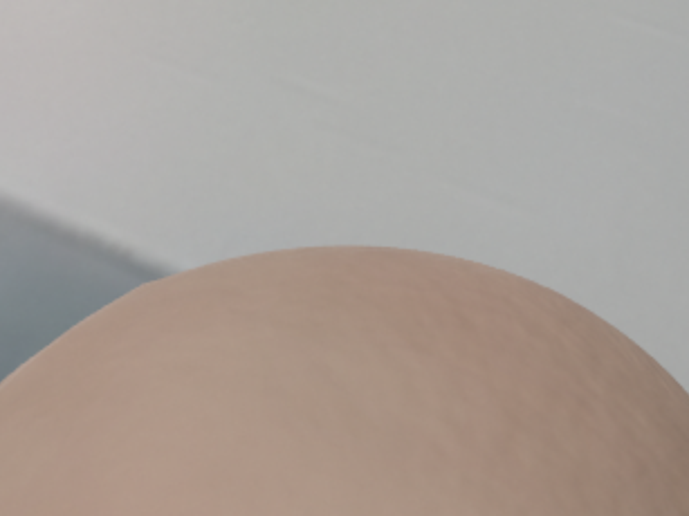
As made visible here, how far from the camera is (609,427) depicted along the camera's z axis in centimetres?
9.1

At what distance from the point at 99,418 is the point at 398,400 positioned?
0.021 meters

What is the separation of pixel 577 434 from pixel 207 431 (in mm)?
26

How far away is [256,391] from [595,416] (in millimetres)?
24

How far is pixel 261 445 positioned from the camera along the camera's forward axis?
0.084 m

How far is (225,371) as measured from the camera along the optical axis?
0.089 metres

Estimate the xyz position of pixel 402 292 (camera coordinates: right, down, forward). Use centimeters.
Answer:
(0.4, 0.3, 9.7)

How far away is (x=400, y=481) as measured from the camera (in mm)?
82

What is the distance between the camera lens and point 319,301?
9.6 centimetres

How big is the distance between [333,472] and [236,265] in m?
0.028

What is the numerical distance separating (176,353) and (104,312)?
1.5cm

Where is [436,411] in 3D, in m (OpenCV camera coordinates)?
(0.006, 0.010, 0.086)

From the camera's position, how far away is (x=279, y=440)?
0.084m

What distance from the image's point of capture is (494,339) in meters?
0.094

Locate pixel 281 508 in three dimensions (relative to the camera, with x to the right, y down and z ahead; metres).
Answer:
(-0.004, 0.016, 0.081)

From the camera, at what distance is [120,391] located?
0.297ft

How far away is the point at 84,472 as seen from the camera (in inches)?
3.39
